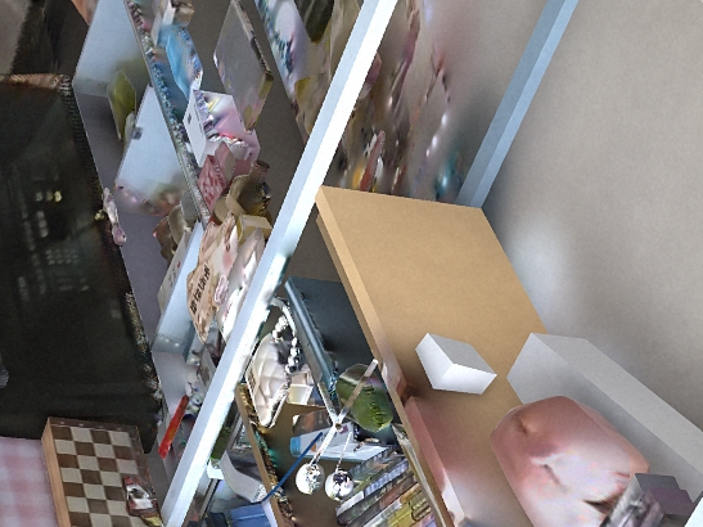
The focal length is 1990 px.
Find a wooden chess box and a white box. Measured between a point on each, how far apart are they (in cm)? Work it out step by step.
Wooden chess box: pixel (80, 460), depth ~ 290.4 cm
White box: pixel (449, 357), depth ~ 221.8 cm
Difference in the image plane ~ 48.4 cm
Depth difference = 290.4 - 221.8 = 68.6 cm
Total distance = sqrt(difference in the image plane**2 + depth difference**2) = sqrt(48.4**2 + 68.6**2) = 84.0 cm
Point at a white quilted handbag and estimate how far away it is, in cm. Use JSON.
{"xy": [276, 369], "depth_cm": 260.8}
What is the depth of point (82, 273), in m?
3.248
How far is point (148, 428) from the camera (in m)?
3.040
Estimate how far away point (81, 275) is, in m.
3.242
